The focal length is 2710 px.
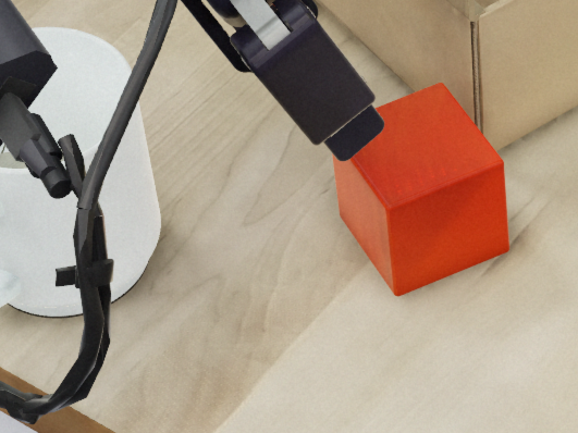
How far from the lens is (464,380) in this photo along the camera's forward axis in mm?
1031

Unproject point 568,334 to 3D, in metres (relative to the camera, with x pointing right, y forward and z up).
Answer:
(0.107, 1.041, -0.045)

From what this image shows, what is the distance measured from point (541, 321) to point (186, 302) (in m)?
0.139

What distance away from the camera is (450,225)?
1.045 m

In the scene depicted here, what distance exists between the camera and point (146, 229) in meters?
1.058

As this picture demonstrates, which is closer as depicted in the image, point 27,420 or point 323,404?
point 27,420

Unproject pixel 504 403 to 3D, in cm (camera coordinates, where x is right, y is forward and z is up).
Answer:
(8.1, 102.1, -7.0)

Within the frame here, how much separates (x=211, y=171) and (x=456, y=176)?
129mm

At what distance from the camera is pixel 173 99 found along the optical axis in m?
1.149

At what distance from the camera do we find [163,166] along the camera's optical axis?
112.2 centimetres

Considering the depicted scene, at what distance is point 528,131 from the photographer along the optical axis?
111.1 cm

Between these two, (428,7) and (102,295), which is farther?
(428,7)

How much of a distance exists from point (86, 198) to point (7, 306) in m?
0.280

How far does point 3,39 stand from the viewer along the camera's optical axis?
0.829 m

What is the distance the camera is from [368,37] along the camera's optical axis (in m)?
1.147

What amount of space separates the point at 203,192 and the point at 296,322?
0.083m

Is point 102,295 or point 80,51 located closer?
point 102,295
